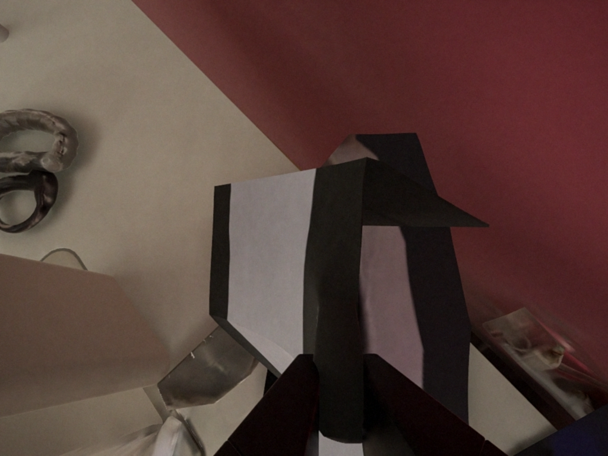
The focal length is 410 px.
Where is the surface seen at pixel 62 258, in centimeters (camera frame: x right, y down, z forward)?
(-16.2, 2.0, 27.6)

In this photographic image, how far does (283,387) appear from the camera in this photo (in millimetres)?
71

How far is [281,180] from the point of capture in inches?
5.10

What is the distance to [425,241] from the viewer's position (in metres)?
0.201

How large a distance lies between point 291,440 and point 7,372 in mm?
132

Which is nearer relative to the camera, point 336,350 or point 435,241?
point 336,350

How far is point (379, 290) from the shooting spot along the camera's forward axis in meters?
0.197

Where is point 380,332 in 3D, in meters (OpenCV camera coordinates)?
(0.036, 0.048, 0.191)

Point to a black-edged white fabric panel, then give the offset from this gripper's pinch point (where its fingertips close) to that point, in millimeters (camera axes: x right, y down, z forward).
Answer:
[295, 274], offset (-8, -20, 26)

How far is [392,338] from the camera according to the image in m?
0.189

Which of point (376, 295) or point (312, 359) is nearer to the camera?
point (312, 359)

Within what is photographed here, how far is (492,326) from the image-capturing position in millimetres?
481

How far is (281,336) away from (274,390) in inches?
2.32

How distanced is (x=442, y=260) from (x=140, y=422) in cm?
17.6

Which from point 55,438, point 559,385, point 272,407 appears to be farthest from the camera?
point 559,385

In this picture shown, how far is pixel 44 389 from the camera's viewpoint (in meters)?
0.154

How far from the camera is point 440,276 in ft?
0.632

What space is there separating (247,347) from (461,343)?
9.5cm

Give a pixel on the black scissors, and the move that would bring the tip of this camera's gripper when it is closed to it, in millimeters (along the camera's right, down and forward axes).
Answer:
(53, 162), offset (-174, -76, 187)
